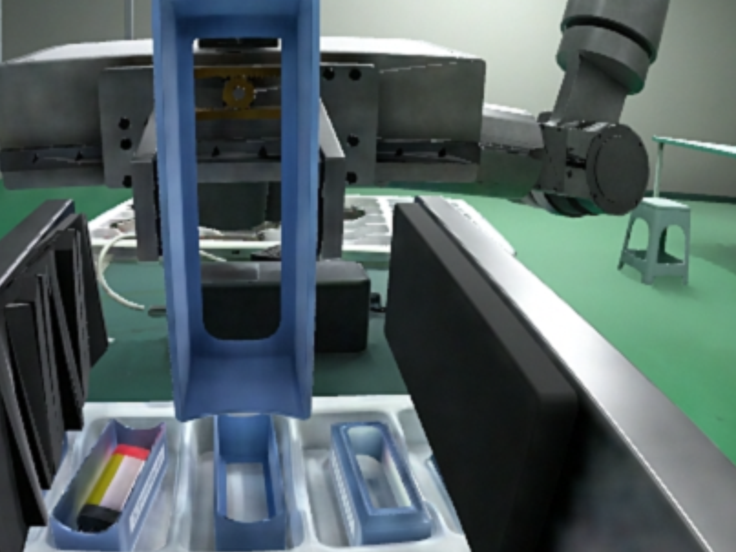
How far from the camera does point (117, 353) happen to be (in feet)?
1.356

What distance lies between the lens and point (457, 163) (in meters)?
0.221

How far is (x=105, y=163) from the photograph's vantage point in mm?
190

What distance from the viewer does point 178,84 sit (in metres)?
0.118

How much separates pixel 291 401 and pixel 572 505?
0.093m

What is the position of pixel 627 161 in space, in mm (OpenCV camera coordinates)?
(219, -95, 522)

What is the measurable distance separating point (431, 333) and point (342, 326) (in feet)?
1.192

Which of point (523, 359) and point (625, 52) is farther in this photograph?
point (625, 52)

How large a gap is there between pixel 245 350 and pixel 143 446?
169 millimetres

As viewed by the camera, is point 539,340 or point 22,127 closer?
point 539,340

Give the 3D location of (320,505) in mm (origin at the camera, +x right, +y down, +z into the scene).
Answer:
(-18, 97, 269)

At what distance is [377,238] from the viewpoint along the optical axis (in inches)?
27.53

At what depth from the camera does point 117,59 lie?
19.1cm

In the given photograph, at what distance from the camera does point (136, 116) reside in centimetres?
18.6

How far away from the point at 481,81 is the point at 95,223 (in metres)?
0.597

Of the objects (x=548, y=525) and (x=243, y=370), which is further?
(x=243, y=370)

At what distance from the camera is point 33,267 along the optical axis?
2.21 inches
